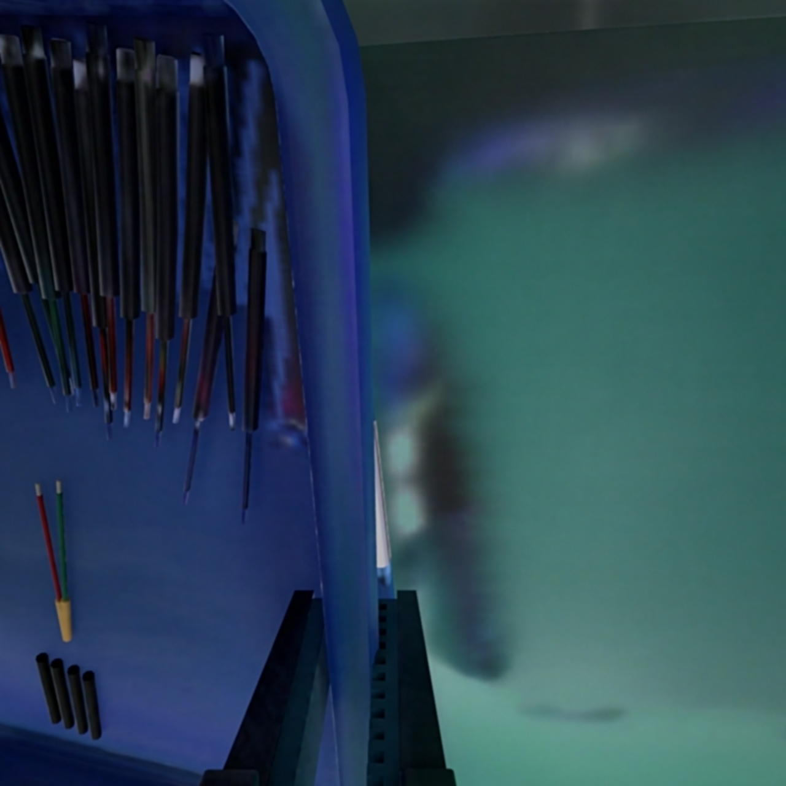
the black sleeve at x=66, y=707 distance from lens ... 0.174 m.
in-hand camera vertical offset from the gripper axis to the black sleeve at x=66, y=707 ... 0.048 m down.
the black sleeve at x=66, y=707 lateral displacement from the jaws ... 0.080 m left.
